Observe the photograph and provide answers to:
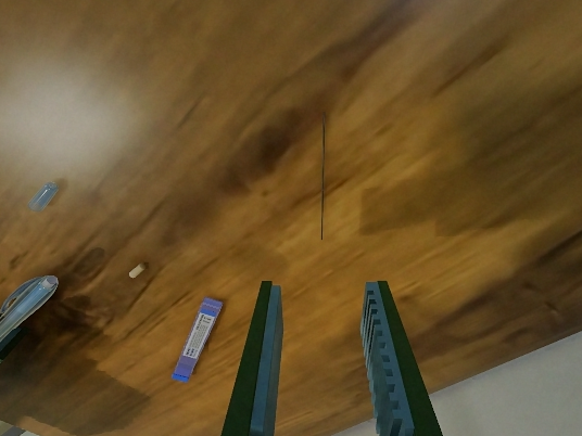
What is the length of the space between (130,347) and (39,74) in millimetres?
158

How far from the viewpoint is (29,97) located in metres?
0.131

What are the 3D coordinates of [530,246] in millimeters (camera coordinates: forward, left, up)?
(151, -118, -14)

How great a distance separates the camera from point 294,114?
0.127 meters

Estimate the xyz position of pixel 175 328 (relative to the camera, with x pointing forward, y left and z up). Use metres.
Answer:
(0.197, 0.068, -0.065)

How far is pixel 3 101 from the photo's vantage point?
133mm

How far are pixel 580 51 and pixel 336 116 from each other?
0.088 m

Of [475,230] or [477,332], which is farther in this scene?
[477,332]

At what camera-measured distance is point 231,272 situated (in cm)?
17.2

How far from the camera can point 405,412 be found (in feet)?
0.234

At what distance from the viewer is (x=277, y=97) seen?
0.407ft

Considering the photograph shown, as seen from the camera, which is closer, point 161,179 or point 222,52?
point 222,52

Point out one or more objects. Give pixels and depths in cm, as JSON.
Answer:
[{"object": "purple pencil lead case", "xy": [205, 313], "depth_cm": 18.1}]

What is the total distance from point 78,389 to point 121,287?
0.114m

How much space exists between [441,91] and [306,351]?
163mm

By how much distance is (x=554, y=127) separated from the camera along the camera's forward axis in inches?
4.78

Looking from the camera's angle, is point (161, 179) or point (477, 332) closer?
point (161, 179)

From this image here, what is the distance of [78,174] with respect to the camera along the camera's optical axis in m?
0.147
